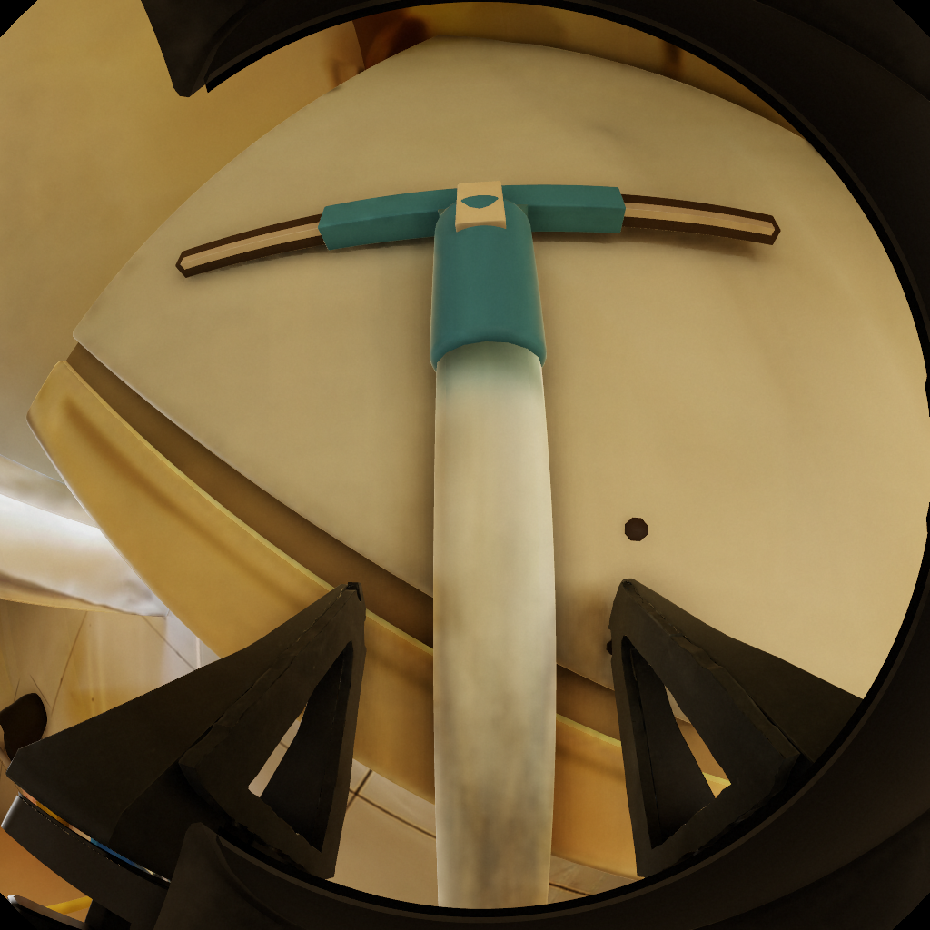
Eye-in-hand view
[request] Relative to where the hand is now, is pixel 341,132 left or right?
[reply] left
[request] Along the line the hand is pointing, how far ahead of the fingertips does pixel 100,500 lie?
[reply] approximately 29 mm
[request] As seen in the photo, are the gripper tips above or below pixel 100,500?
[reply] below
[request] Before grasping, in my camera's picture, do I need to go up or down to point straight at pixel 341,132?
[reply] up
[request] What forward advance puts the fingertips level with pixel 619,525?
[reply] approximately 21 mm
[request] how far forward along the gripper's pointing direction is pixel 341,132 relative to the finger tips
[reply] approximately 175 mm
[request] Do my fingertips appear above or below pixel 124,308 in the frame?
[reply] below
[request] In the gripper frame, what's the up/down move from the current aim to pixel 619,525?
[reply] 9 mm up
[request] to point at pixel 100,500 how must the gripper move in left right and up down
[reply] 146 mm left / 5 mm up
